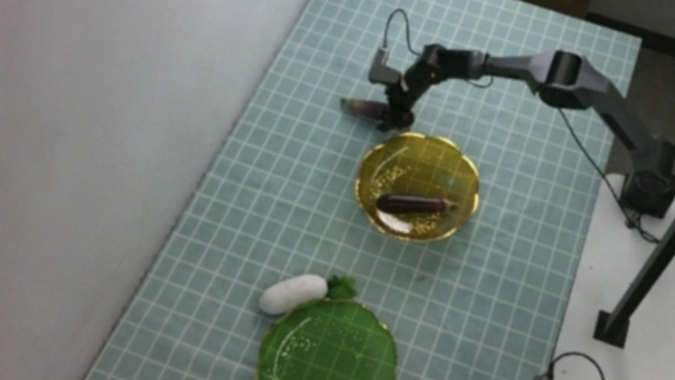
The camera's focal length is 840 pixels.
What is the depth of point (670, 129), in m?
2.77
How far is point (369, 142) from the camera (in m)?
1.79
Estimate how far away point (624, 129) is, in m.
1.55
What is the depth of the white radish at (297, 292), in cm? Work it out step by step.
Real size ≈ 18.0 cm
Edges: (259, 300), (355, 281)
Apparent size = √((355 − 259)² + (300 − 281)²) = 98 px
Distance = focal length × real size / apparent size = 840 × 18.0 / 98 = 154.3 cm
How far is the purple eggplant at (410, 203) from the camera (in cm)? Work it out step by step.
Real size ≈ 16.4 cm
Edges: (375, 203), (458, 203)
Apparent size = 458 − 375 = 83 px
Distance = focal length × real size / apparent size = 840 × 16.4 / 83 = 166.0 cm
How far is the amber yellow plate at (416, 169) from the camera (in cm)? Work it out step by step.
Real size ≈ 24.4 cm
Edges: (357, 179), (477, 196)
Apparent size = √((477 − 357)² + (196 − 179)²) = 121 px
Distance = focal length × real size / apparent size = 840 × 24.4 / 121 = 169.4 cm
